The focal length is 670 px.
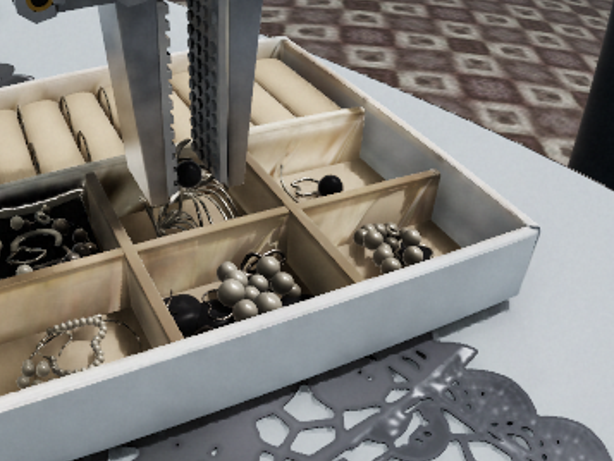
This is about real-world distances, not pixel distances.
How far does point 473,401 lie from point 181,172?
0.096 m

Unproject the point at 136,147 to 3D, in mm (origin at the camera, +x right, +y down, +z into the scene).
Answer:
(-43, -21, 166)

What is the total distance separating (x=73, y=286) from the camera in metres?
0.163

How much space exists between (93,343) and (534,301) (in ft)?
0.422

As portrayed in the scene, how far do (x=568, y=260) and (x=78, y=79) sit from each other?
0.629ft

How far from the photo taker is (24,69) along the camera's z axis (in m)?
0.313

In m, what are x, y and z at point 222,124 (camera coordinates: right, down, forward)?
(-0.022, -0.027, 0.171)

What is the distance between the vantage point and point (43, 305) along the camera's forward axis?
162mm

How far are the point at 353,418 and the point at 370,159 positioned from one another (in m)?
0.111

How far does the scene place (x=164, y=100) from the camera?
0.520ft

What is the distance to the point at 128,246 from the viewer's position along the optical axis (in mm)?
168

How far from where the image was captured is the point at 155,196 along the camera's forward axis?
172mm

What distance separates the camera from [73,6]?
13.3 cm

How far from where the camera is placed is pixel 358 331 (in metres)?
0.160
